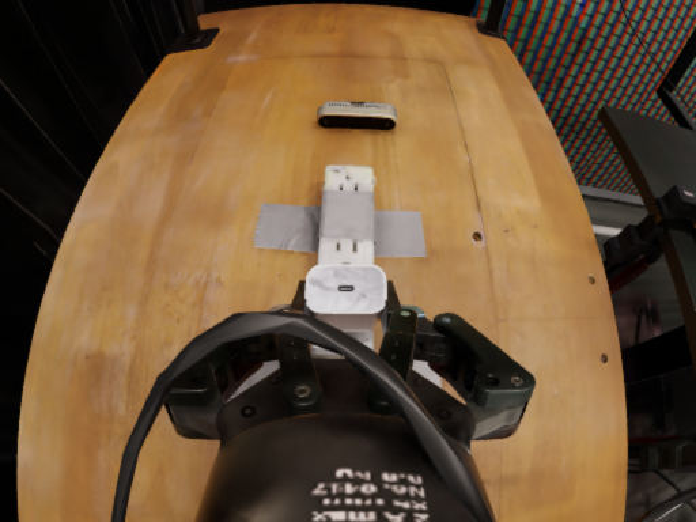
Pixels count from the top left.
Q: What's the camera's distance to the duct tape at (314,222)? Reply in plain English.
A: Estimated at 29.6 cm.
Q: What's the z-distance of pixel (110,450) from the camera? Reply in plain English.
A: Approximately 20.5 cm.
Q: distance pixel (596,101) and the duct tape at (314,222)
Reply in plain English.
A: Best guess: 105.1 cm.
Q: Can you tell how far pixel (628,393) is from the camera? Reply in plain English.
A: 89.1 cm.
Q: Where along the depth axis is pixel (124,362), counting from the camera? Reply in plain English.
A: The camera is 24.0 cm from pixel (124,362).
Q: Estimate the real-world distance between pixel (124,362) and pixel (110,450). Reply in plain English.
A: roughly 8.1 cm
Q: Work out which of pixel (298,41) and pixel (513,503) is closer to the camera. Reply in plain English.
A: Should be pixel (513,503).
